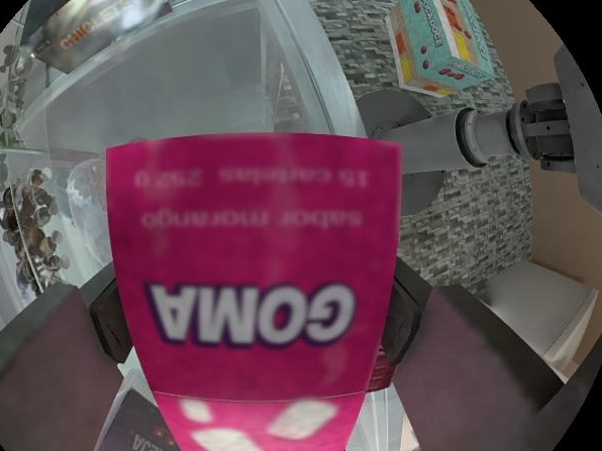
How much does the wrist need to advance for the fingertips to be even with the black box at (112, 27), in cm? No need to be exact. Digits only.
11
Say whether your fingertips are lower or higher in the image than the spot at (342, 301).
higher
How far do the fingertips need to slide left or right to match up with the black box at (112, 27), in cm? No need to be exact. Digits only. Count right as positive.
-13
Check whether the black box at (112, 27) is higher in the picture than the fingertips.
yes
